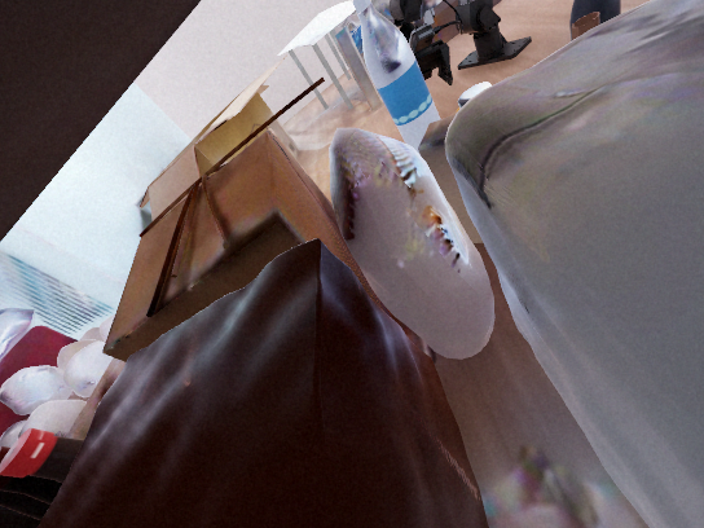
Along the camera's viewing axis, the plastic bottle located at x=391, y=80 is 58 centimeters out.
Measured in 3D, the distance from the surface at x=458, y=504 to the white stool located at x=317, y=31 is 130 centimeters.
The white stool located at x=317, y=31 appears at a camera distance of 102 centimeters.
